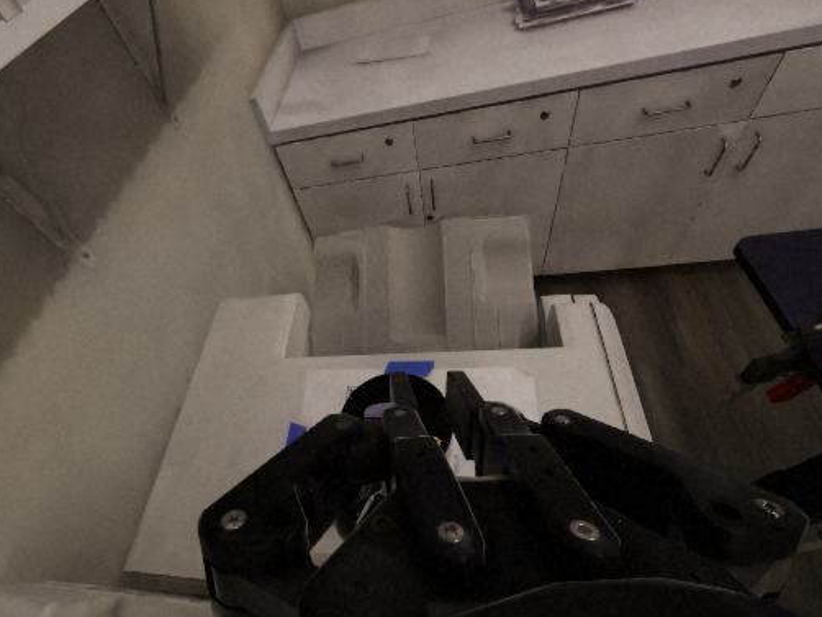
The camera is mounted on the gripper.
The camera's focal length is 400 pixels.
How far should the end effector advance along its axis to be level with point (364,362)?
329 millimeters

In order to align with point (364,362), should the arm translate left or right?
Left

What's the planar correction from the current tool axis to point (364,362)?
18 millimeters to the left / 108 millimeters down

